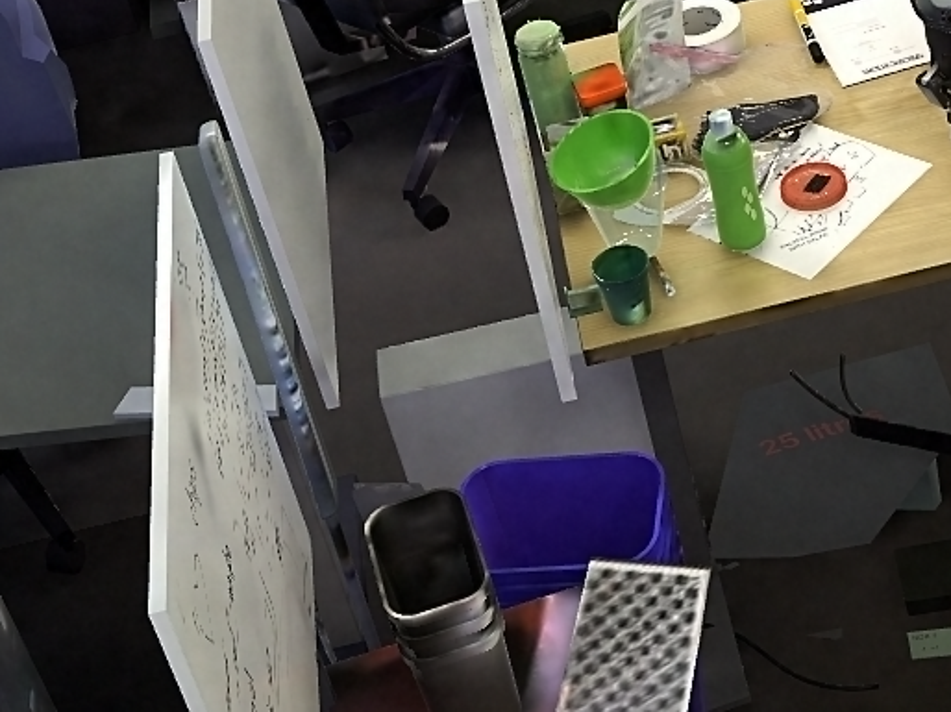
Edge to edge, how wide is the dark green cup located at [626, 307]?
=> Approximately 0.07 meters.
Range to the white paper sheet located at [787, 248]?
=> Approximately 3.04 meters.
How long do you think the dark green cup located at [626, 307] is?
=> Approximately 0.10 meters.
